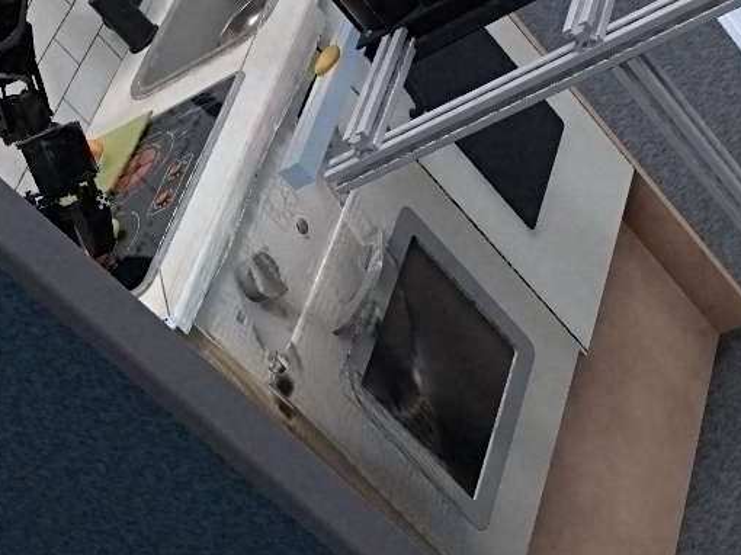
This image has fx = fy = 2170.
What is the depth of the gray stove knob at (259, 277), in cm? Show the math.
Actual size ≈ 3.6 cm
Opposite edges: (249, 257), (270, 298)
Apparent size = √((270 - 249)² + (298 - 257)²) = 46 px
Depth = focal length · actual size / apparent size = 2170 · 3.6 / 46 = 169.8 cm
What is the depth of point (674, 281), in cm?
233.1
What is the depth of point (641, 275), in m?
2.282
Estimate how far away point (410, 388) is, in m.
1.831
